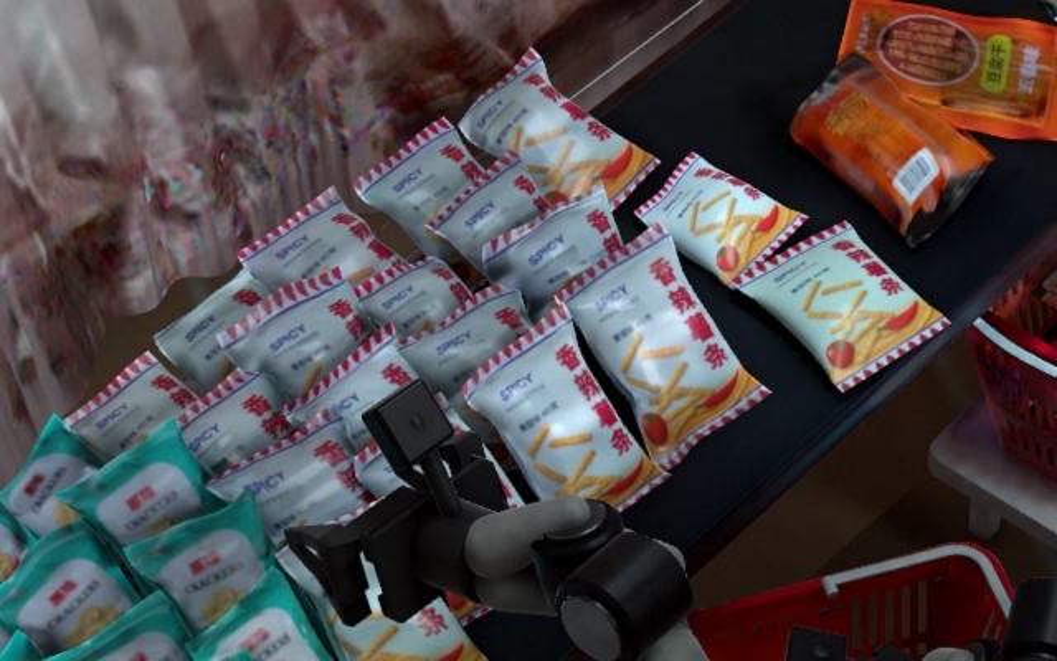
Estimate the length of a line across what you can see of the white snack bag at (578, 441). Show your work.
True size ≈ 14.6 cm
Endpoints: (510, 345), (626, 507)
Size in pixels = √((626 − 510)² + (507 − 345)²) = 199 px
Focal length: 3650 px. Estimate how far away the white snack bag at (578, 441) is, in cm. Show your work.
Distance = focal length × true size ÷ size in pixels = 3650 × 14.6 ÷ 199 = 267.8 cm
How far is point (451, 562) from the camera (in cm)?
221.9
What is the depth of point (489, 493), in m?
2.284
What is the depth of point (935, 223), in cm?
276.2
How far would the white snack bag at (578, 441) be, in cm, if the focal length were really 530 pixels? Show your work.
Distance = focal length × true size ÷ size in pixels = 530 × 14.6 ÷ 199 = 38.9 cm
